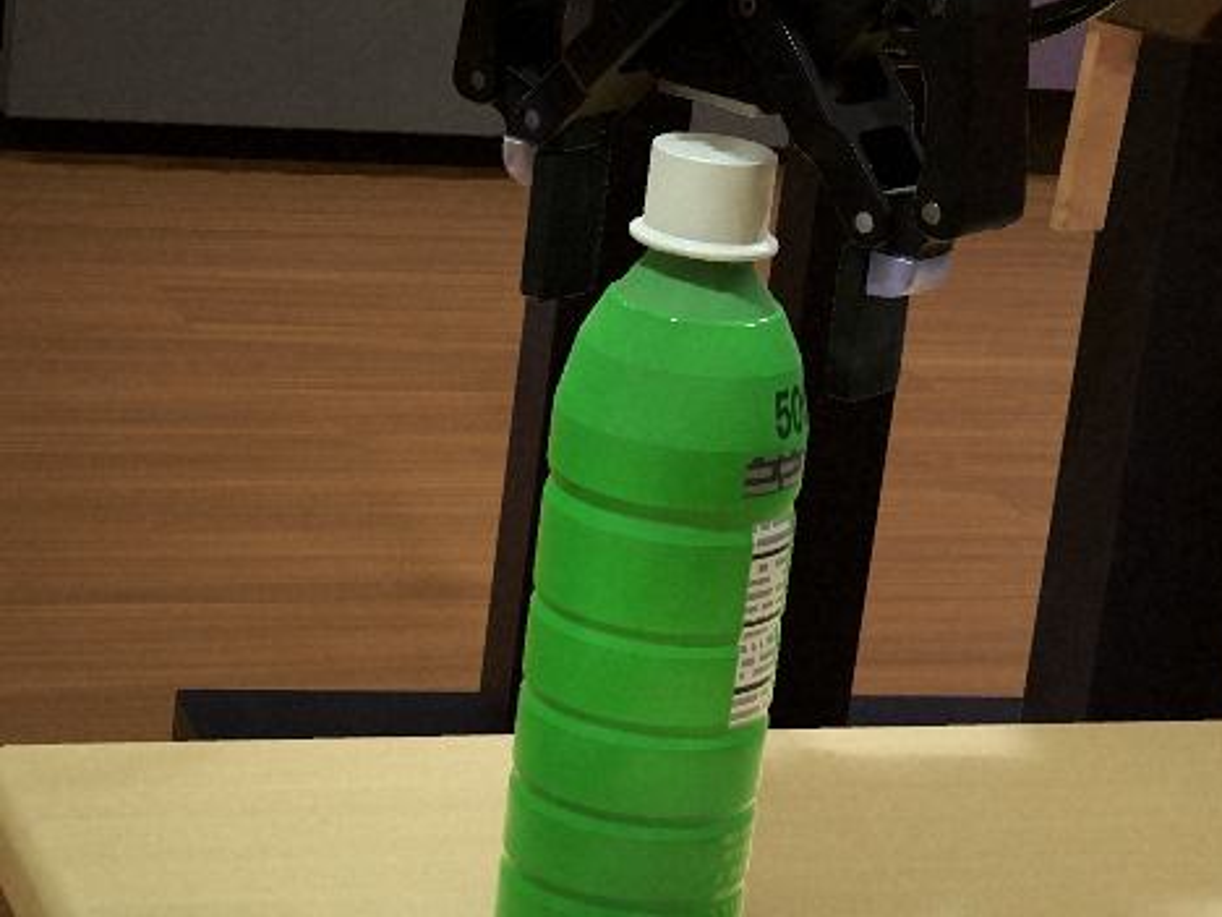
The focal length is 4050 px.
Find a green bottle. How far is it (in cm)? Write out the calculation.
Pixel: (690, 701)
Opposite edges: (532, 576), (783, 606)
Apparent size = sqrt((783 - 532)**2 + (606 - 576)**2) = 253 px
True size ~ 6.1 cm
Depth = focal length * true size / apparent size = 4050 * 6.1 / 253 = 97.6 cm
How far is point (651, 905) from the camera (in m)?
0.98
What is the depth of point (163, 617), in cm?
251.7
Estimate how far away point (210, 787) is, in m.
1.10
